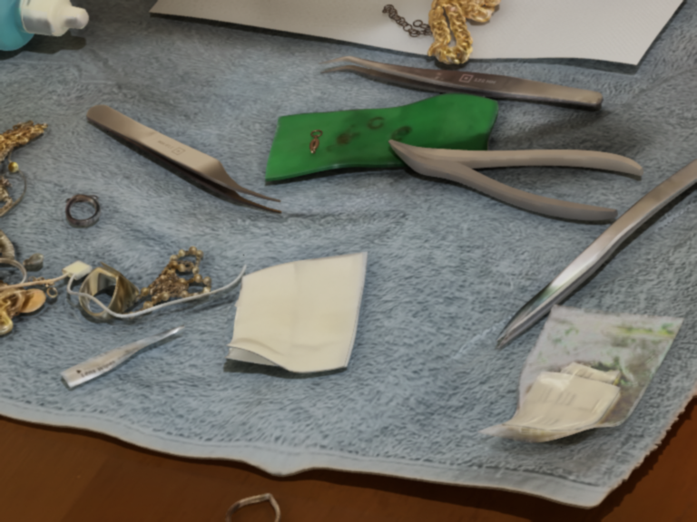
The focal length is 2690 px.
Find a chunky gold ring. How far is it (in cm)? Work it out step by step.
Location: (108, 275)
Endpoints: (87, 275), (132, 300)
Size in the image = √((132 - 87)² + (300 - 275)²) = 51 px
Actual size ≈ 1.9 cm
Depth = focal length × actual size / size in the image = 2690 × 1.9 / 51 = 100.2 cm
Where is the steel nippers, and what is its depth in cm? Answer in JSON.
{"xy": [448, 161], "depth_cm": 99.5}
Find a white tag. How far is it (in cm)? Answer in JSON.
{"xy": [76, 267], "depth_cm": 99.9}
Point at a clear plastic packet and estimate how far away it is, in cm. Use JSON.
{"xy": [585, 364], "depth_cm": 89.5}
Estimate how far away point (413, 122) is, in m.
1.025
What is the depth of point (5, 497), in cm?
92.6
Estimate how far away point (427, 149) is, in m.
1.003
